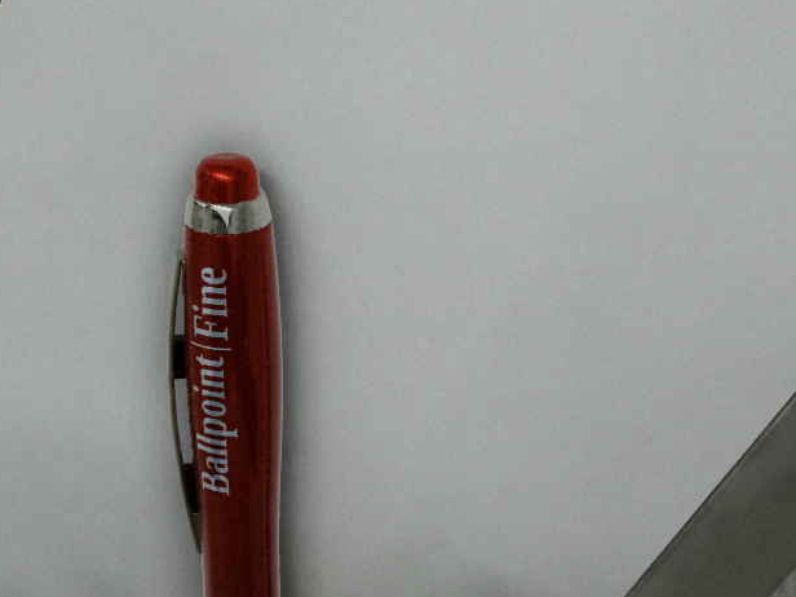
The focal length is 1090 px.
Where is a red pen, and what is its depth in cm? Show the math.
Location: (244, 513)
Opposite edges: (174, 453), (281, 451)
Size in pixels = √((281 - 174)² + (453 - 451)²) = 107 px
True size ≈ 1.4 cm
Distance from the camera = focal length × true size / size in pixels = 1090 × 1.4 / 107 = 14.3 cm
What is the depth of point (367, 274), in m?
0.146
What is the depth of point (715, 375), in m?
0.152
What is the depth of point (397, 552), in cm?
16.3
